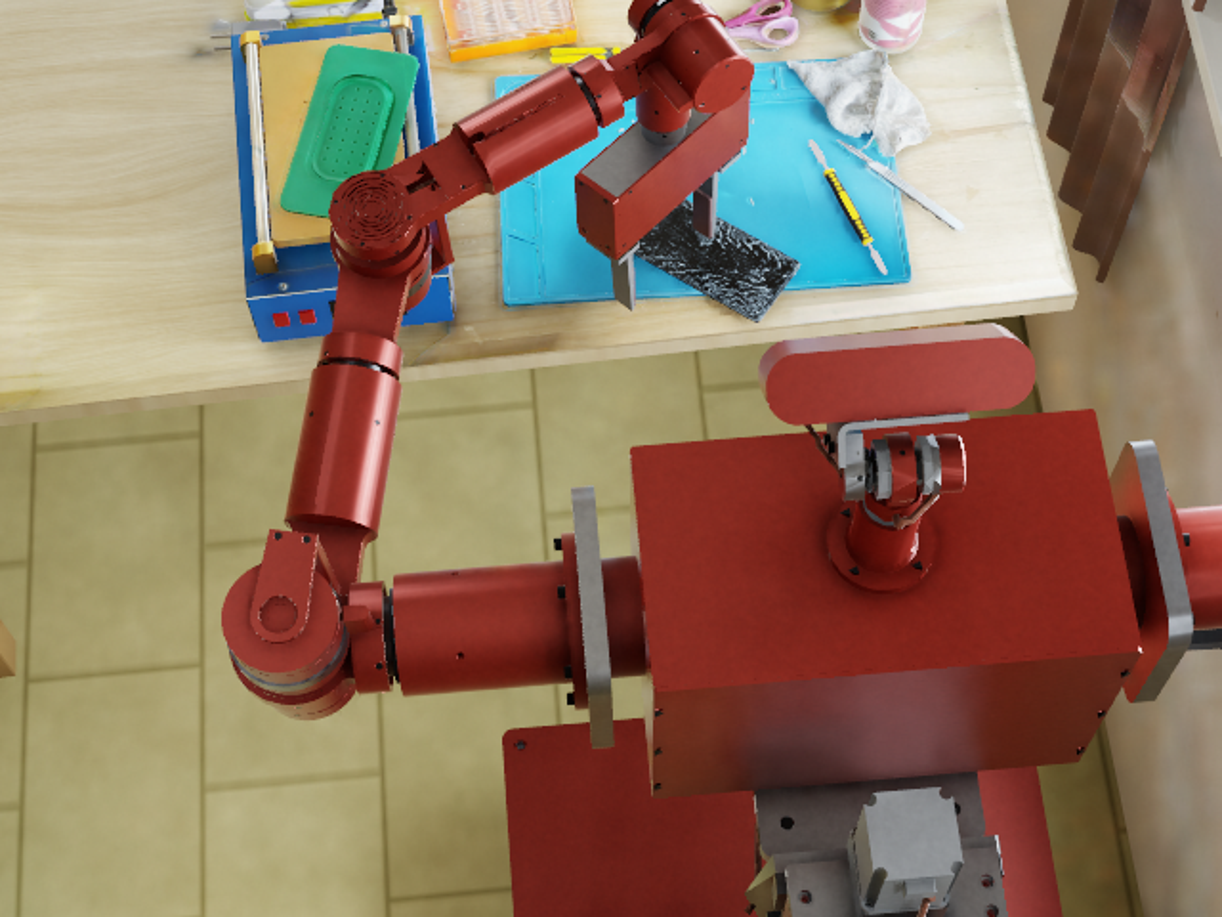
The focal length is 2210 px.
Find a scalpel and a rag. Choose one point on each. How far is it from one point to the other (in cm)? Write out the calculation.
Scalpel: at (934, 211), depth ≈ 196.6 cm
Rag: at (846, 92), depth ≈ 200.0 cm
Gap across the image ≈ 13.3 cm
Depth gap = 200.0 − 196.6 = 3.4 cm
Total distance = √(gap across the image² + depth gap²) = √(13.3² + 3.4²) = 13.7 cm
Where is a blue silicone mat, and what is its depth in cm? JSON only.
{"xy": [772, 155], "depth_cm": 199.6}
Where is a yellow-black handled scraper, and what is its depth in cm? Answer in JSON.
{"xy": [854, 220], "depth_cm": 195.6}
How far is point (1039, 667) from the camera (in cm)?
137.3
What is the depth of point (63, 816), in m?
2.605
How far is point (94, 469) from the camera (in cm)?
280.0
